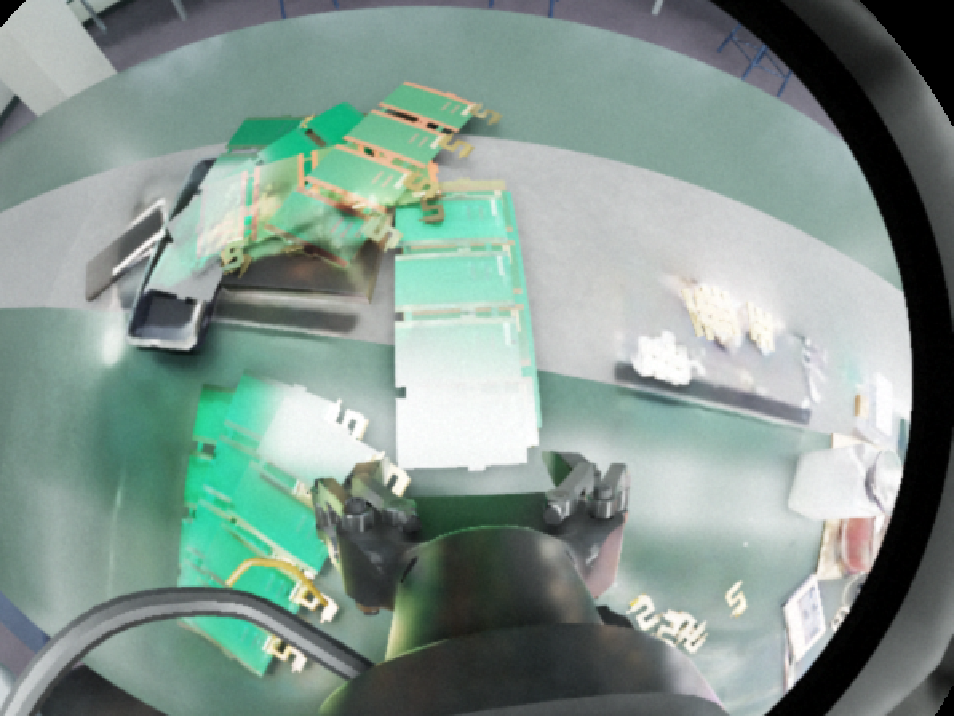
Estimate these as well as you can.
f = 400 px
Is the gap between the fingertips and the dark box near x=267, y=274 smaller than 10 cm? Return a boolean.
false
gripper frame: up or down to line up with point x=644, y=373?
up
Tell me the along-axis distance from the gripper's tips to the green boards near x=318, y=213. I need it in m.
approx. 0.054 m
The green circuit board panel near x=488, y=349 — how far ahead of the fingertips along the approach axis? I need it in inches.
approx. 1.2 in
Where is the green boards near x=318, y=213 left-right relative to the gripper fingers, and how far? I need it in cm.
10.5 cm to the left
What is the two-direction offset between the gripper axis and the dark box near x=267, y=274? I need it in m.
0.142 m to the left and 0.119 m up
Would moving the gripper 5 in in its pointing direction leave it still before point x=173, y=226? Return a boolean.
false
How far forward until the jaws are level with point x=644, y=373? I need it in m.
approx. 0.035 m
